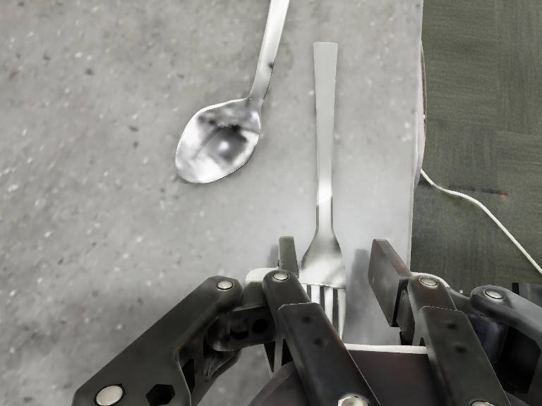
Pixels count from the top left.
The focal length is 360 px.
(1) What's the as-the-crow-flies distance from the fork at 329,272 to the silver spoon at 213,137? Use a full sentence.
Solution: As the crow flies, the fork at 329,272 to the silver spoon at 213,137 is 0.089 meters.
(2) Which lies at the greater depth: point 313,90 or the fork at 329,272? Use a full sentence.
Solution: For point 313,90 versus the fork at 329,272, the deeper object is point 313,90.
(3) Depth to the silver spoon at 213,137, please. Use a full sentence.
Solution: The silver spoon at 213,137 has a depth from the camera of 0.184 meters.
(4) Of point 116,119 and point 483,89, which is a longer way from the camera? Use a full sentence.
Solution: Of the two, point 116,119 and point 483,89, the farther is point 483,89.
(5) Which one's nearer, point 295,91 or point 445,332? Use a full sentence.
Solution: Looking at point 295,91 and point 445,332, what sits nearer the lens is point 445,332.
